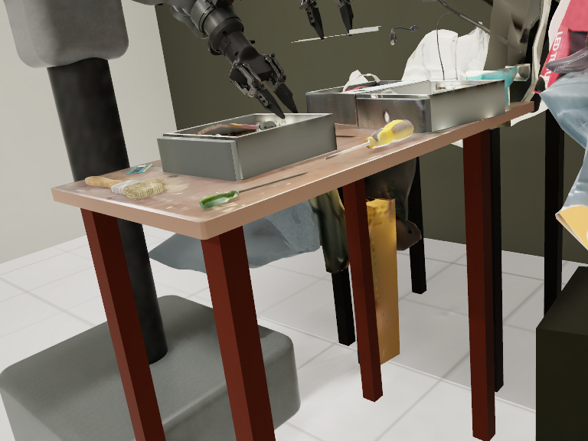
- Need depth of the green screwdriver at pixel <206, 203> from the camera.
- It's roughly 0.67 m from the lens.
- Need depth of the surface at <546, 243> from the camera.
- It's roughly 1.79 m from the lens.
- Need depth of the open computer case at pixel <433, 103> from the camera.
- It's roughly 0.97 m from the lens.
